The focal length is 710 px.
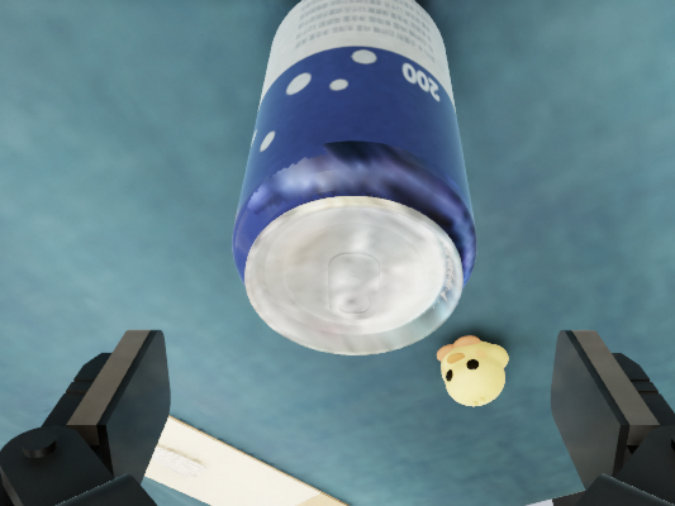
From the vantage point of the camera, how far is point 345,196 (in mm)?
158

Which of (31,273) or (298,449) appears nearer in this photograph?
(31,273)

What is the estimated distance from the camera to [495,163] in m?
0.294

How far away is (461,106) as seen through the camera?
10.87 inches

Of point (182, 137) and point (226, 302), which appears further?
point (226, 302)

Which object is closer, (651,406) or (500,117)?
(651,406)

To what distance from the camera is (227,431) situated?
43.9 cm

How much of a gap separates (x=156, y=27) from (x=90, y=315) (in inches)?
6.72

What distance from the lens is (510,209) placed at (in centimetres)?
31.1

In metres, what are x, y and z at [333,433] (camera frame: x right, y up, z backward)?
(-0.002, -0.112, -0.437)

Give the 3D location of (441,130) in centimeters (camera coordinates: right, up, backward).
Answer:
(2.7, 3.2, -18.5)

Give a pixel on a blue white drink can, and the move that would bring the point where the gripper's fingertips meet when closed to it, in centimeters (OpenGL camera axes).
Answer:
[315,189], offset (-1.0, 3.8, -0.2)

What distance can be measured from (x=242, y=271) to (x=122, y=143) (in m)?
0.137

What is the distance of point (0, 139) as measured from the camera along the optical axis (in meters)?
0.294

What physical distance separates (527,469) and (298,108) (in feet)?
1.170

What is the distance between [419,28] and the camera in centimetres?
22.3

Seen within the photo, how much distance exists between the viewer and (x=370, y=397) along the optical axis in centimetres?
41.0

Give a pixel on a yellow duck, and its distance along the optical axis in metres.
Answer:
(481, 367), 0.352 metres

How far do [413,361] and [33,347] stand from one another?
20.7cm
